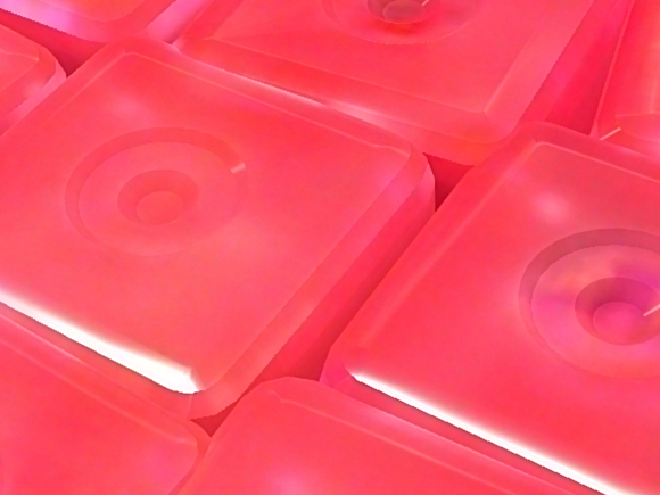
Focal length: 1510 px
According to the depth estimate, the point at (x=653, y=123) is 20cm from the camera.
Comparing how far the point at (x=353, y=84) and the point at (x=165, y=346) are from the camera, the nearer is the point at (x=165, y=346).
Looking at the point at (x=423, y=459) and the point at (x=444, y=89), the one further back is the point at (x=444, y=89).
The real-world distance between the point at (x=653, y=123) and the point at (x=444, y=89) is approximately 3cm.
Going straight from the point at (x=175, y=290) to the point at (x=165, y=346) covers 1cm.
